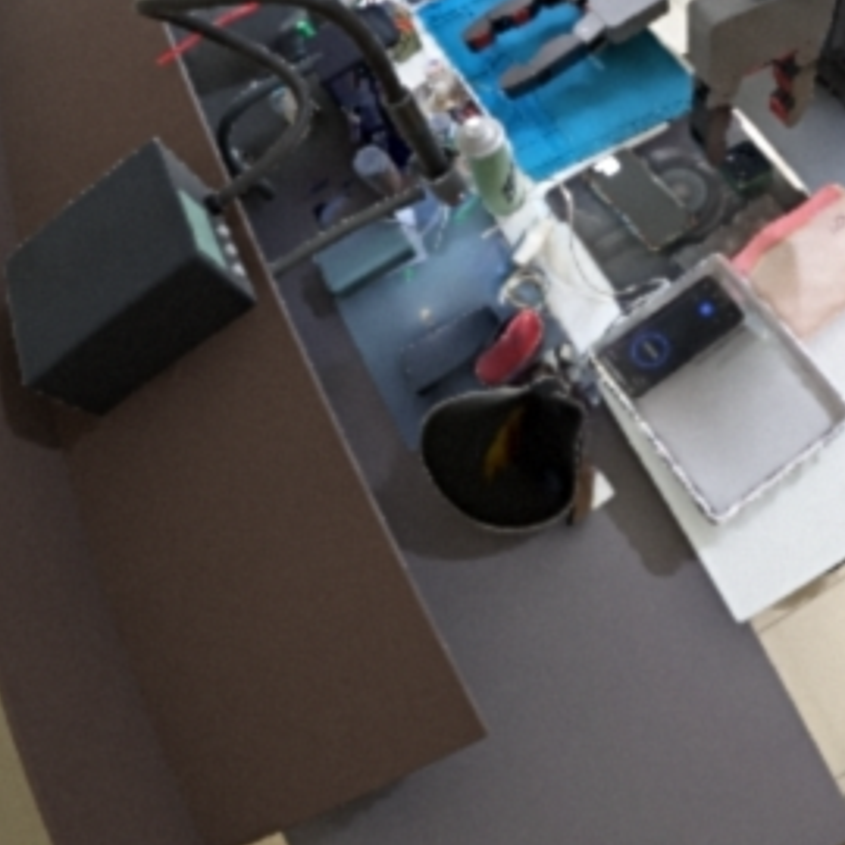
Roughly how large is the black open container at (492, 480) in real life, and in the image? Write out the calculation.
Physical span ≈ 19.6 cm
Opposite edges: (428, 477), (578, 444)
Span in the image = √((578 - 428)² + (477 - 444)²) = 154 px
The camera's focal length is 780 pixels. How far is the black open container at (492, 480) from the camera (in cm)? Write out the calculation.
Depth = focal length · physical span / span in the image = 780 · 19.6 / 154 = 99.3 cm
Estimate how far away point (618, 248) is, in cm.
105.1
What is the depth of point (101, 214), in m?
0.722
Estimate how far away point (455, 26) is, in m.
1.205
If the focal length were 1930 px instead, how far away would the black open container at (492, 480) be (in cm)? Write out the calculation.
Depth = focal length · physical span / span in the image = 1930 · 19.6 / 154 = 245.6 cm
